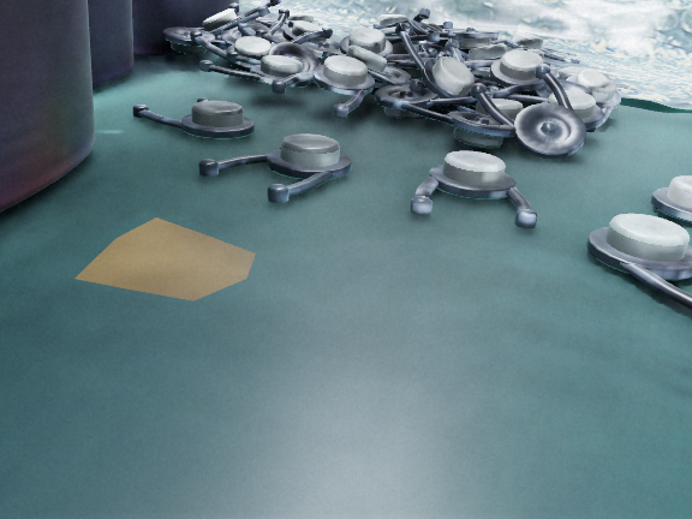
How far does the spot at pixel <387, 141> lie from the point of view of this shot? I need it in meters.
0.166 metres
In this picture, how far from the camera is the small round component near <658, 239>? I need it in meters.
0.105 metres
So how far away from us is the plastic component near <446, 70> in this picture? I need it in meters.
0.184 metres
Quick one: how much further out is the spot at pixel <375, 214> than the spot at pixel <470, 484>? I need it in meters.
0.059 metres
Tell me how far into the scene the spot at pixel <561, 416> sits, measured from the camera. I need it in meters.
0.072 metres
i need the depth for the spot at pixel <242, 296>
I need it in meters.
0.090 metres
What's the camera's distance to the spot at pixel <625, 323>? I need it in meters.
0.092 metres
